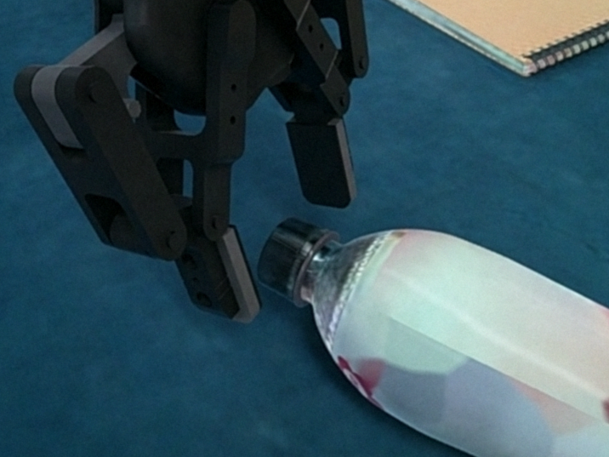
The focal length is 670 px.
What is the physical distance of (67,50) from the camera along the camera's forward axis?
424mm

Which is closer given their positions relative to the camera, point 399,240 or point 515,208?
point 399,240

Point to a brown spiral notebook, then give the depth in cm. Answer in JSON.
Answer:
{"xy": [558, 17], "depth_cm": 46.4}

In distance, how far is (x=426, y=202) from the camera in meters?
0.337

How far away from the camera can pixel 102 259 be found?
0.298m

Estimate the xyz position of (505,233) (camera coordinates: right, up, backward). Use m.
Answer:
(0.095, -0.002, -0.324)

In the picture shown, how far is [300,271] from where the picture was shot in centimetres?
24.1

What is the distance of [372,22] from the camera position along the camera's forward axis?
468 millimetres

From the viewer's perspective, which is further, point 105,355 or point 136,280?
point 136,280

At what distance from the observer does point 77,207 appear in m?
0.321

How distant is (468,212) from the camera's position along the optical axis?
0.333 metres

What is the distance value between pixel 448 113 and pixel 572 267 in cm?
12.3

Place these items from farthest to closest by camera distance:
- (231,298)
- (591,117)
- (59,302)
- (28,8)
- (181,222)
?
(28,8)
(591,117)
(59,302)
(231,298)
(181,222)

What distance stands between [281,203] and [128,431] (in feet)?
0.442

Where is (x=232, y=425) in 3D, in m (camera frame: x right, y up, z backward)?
(-0.026, -0.072, -0.245)

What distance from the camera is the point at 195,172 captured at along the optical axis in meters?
0.190

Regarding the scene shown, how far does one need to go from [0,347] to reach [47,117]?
0.460 feet

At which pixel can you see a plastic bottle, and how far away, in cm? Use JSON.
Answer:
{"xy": [537, 411], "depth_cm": 19.8}

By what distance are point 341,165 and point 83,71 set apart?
0.126 m
